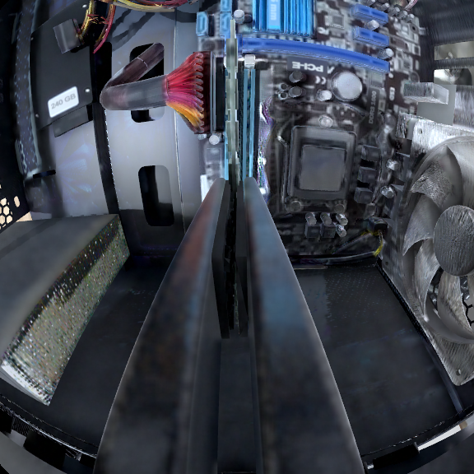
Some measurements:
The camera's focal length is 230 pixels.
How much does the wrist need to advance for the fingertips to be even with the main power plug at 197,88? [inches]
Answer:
Still 1.7 inches.
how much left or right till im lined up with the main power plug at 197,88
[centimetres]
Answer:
Around 2.0 centimetres to the left.
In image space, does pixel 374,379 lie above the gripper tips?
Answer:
No.
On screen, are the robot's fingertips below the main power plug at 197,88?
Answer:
Yes.
